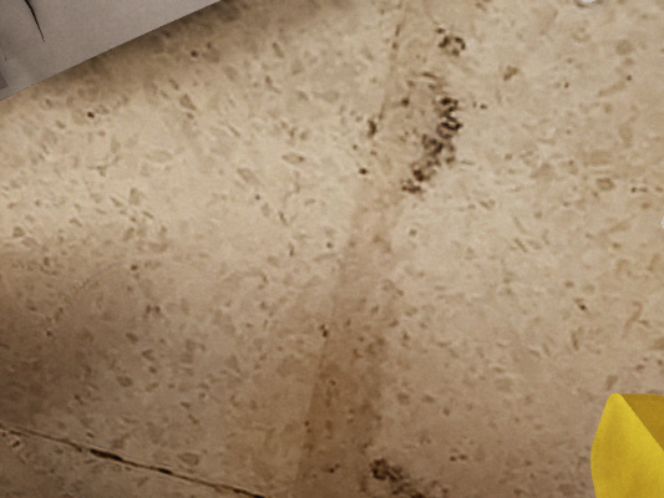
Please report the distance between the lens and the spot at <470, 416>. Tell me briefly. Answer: About 38 centimetres.
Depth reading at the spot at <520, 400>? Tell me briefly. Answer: Its depth is about 37 centimetres.
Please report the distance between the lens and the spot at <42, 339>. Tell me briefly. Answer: Its depth is about 40 centimetres.
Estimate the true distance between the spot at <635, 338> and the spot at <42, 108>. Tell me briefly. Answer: ~28 centimetres
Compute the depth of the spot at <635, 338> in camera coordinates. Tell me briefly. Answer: About 36 centimetres from the camera.
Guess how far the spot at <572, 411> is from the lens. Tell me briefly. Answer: 37 centimetres or so.
